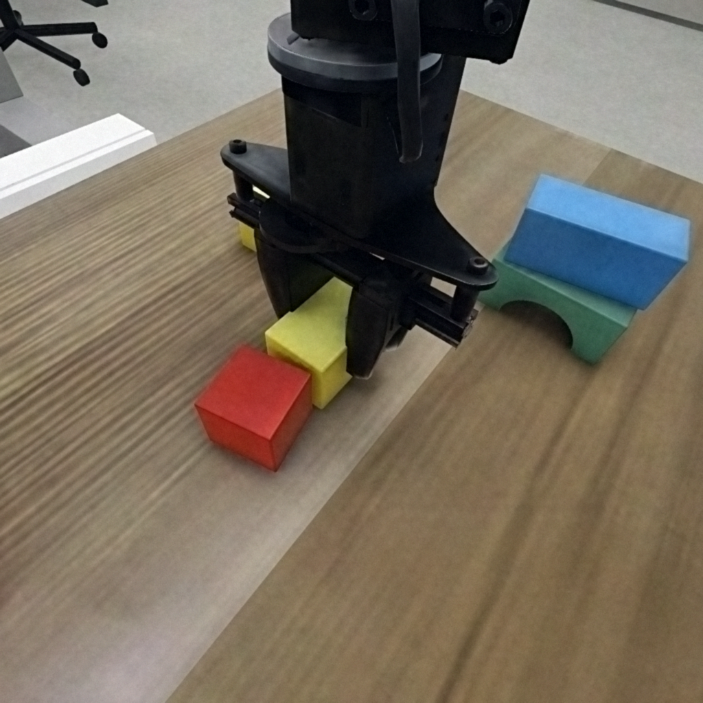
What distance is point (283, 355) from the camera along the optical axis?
0.170m

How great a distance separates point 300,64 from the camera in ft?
0.306

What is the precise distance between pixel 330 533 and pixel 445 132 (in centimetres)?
13.4

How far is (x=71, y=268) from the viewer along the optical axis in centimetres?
21.8

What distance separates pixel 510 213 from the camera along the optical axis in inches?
10.54

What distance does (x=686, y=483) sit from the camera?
0.173m

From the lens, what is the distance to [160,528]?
0.496 feet

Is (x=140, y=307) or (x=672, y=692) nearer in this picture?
(x=672, y=692)

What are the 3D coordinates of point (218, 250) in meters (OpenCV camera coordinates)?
(-0.069, -0.052, 0.233)

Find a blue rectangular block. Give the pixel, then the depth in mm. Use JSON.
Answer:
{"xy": [552, 222], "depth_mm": 178}

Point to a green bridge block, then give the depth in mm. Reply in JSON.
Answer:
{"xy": [598, 332], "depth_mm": 191}

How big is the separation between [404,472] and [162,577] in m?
0.088

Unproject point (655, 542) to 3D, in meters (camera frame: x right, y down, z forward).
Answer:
(0.107, 0.067, 0.159)

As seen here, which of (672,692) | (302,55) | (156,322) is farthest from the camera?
(156,322)

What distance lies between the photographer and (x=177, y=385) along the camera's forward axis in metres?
0.184

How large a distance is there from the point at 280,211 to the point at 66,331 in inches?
4.61

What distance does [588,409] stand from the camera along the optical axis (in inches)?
7.48

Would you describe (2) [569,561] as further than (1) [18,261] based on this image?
No

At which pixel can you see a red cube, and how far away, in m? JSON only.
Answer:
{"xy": [249, 416], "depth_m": 0.147}

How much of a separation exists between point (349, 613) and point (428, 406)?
0.081 m
